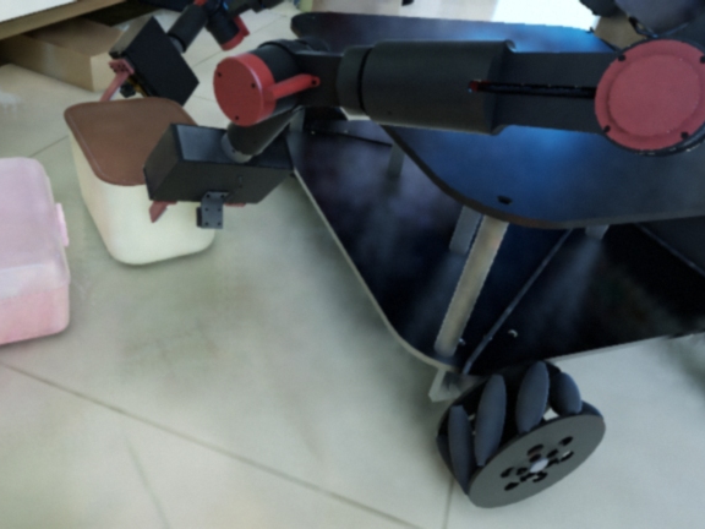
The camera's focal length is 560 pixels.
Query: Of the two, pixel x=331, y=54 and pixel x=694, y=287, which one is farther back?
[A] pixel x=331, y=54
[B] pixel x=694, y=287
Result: B
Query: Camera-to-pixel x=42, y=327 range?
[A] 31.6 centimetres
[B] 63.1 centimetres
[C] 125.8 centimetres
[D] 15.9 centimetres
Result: B
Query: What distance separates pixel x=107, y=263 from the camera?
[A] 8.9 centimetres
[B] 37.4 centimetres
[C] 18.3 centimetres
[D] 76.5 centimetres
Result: D
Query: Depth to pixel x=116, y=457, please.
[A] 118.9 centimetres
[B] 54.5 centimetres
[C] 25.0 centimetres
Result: B
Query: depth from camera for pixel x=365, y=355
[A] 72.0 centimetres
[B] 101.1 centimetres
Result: A
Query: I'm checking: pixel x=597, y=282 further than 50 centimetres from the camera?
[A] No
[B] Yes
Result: B
